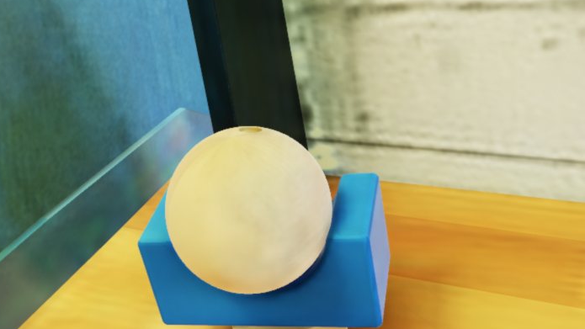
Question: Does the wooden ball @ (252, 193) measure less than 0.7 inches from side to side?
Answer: No

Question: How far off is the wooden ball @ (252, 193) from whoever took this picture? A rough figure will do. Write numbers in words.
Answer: Seven inches

